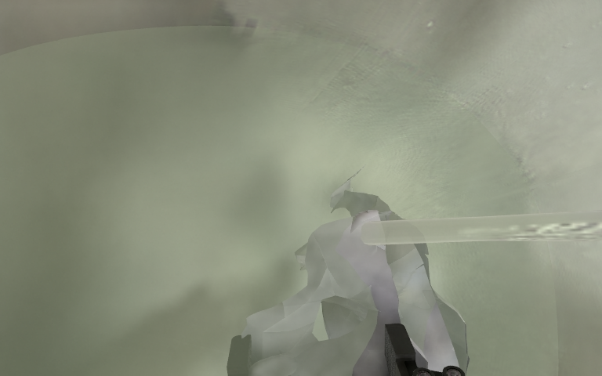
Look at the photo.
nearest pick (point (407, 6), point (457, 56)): point (407, 6)
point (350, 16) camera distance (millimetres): 184
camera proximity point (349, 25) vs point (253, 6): point (253, 6)
